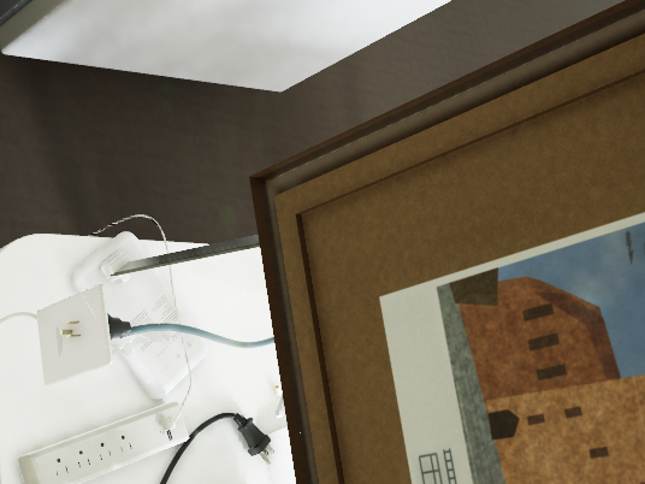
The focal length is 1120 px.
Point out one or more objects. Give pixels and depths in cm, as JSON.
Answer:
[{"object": "wall outlet", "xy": [98, 344], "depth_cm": 101.8}, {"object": "blue grey power cable", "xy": [126, 342], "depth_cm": 113.2}, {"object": "white power strip", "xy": [86, 452], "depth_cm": 123.1}, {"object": "black power cord", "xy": [261, 440], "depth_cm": 141.6}]

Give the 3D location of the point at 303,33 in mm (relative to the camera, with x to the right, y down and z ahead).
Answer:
(-38, -422, 2261)

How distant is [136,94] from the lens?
2.427m

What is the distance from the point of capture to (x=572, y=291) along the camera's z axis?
678 mm

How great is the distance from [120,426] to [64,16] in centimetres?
95.7

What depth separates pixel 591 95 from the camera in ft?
2.212

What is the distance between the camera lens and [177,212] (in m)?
2.418

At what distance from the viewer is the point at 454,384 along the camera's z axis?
0.738 metres

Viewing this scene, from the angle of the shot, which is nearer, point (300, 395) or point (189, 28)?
point (300, 395)

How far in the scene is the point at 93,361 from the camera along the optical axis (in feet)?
3.355

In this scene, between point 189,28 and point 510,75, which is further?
point 189,28

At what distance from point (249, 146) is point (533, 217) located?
6.427ft

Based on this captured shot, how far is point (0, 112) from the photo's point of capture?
2.175 m

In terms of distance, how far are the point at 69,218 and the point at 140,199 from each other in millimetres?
186

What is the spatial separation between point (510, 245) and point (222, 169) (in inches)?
73.70

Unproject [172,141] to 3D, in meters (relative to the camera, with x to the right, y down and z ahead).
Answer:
(-0.330, -0.221, 2.462)

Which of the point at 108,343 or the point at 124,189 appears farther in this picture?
the point at 124,189

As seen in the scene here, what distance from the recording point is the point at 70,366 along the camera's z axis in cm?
104.9
